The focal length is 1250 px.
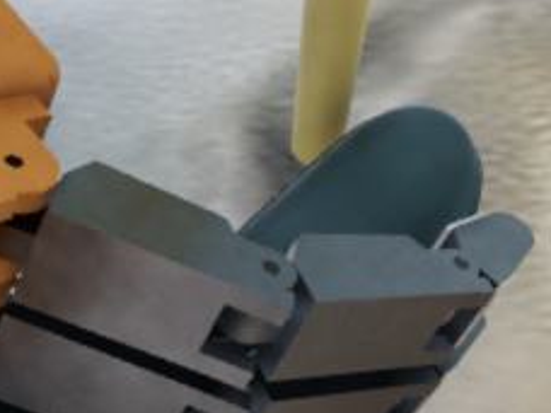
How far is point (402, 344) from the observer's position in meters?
0.342

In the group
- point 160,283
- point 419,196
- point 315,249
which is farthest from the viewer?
point 419,196

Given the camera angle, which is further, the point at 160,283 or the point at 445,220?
the point at 445,220

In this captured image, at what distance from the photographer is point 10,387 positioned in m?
0.330

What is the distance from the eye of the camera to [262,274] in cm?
30.7

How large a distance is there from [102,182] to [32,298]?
0.110 ft

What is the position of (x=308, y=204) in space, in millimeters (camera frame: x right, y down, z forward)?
(13, -1, 489)

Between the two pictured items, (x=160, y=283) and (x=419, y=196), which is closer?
(x=160, y=283)

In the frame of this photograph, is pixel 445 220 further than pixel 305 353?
Yes

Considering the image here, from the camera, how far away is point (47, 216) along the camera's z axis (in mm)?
293

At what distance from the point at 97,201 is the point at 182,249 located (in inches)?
0.92

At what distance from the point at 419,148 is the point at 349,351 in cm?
18.2

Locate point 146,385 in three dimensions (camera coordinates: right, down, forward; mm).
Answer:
(-34, 47, 325)

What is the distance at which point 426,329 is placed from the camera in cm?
34.2

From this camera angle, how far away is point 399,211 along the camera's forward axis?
48.8cm

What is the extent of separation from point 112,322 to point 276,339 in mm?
43

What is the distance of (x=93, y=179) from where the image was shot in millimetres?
308

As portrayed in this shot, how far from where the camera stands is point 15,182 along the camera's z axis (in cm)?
29.6

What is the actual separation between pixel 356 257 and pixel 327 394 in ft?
0.137

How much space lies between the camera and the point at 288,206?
19.34 inches

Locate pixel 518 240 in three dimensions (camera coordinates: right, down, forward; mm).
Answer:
(72, 10, 369)

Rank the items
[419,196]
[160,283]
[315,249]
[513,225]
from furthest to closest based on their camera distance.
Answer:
[419,196] → [513,225] → [315,249] → [160,283]

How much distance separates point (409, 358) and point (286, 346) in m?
0.048
